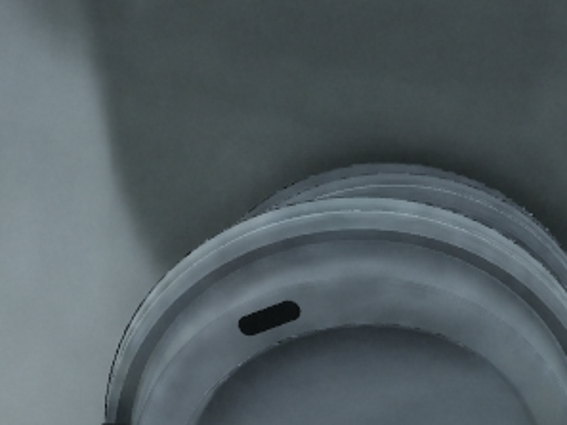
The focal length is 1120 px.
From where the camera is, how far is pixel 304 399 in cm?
18.8

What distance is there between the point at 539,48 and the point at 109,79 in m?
0.089

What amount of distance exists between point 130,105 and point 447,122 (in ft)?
0.218

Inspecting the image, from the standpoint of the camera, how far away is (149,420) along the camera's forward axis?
0.612 feet

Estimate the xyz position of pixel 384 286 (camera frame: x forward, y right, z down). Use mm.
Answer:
(176, 16, 12)

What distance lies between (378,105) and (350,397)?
70mm

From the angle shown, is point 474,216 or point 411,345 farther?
point 474,216

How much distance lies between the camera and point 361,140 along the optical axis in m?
0.234

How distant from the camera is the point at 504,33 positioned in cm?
22.4

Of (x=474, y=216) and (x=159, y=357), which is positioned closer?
(x=159, y=357)

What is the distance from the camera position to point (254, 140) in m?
0.236

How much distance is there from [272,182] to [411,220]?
0.061m

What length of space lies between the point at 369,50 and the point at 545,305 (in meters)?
0.070

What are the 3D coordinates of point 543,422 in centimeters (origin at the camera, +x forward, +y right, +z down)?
(18.2, 4.2, 3.4)

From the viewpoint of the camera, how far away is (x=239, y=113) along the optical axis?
0.770ft

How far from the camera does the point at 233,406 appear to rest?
191 mm

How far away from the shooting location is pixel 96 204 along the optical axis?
244 millimetres

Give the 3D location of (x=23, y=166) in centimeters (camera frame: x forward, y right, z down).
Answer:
(24.3, -5.5, -1.0)

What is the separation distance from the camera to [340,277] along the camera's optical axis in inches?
6.95
